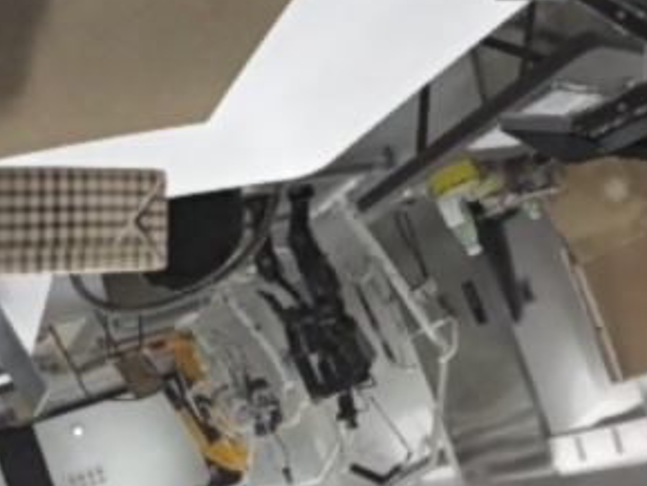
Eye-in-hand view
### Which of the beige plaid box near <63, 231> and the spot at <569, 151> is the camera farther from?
The spot at <569, 151>.

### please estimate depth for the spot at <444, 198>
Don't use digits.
One hundred forty-six centimetres.

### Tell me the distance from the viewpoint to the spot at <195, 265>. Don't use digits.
One hundred forty-one centimetres.

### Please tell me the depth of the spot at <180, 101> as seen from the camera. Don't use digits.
Thirty-two centimetres.

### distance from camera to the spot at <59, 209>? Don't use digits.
Sixteen centimetres.

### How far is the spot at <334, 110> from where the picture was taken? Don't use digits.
Seventy-two centimetres.

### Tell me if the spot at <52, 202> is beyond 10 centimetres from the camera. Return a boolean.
True

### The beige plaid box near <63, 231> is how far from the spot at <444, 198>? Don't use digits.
One hundred thirty-five centimetres.

